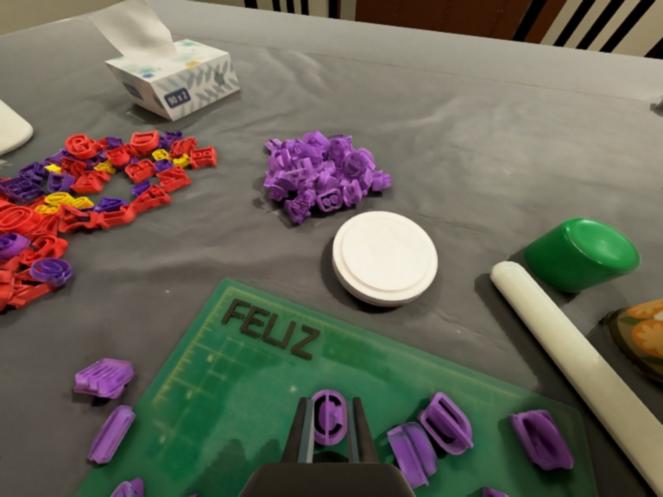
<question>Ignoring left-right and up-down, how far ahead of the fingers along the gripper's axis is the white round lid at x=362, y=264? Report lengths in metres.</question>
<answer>0.089 meters</answer>
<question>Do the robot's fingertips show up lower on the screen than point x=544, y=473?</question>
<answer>no</answer>
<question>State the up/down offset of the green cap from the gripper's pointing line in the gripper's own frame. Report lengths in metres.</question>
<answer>0.082 meters up</answer>
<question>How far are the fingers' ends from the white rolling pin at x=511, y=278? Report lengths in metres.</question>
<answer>0.185 meters</answer>
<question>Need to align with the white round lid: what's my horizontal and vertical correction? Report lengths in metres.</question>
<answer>0.029 meters right, 0.072 meters up</answer>
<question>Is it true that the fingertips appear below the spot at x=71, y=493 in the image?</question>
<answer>no</answer>
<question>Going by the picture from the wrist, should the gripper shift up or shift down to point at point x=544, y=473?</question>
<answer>down</answer>
